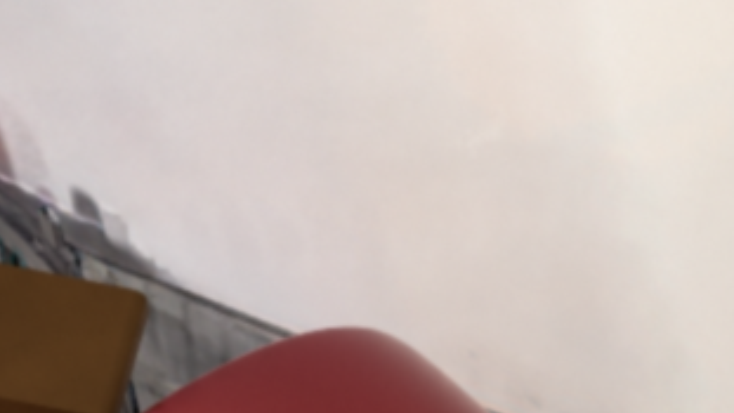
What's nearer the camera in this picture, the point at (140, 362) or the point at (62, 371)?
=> point at (62, 371)
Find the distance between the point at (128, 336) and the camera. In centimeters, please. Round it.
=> 22
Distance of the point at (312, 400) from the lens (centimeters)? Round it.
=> 22
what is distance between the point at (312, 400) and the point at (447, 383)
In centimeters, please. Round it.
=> 2
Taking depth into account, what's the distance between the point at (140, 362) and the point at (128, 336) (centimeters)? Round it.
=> 64
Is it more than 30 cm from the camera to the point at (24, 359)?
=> no
